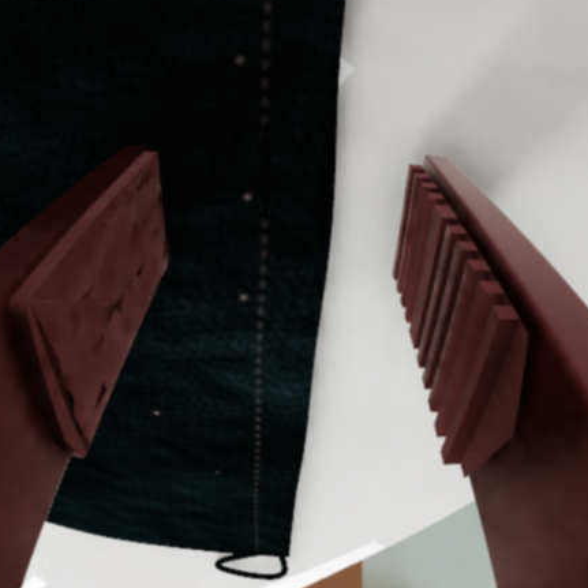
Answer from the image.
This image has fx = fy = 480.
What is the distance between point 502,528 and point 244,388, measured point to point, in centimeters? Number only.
7.5

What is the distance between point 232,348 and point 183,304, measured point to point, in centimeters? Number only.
1.4

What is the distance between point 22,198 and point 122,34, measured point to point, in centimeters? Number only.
3.8

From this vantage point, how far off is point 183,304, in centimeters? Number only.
9.4

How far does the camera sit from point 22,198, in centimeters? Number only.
8.2

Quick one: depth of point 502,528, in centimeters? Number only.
3.8

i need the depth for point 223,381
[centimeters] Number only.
10.5

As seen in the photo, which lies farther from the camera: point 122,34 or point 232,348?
point 232,348

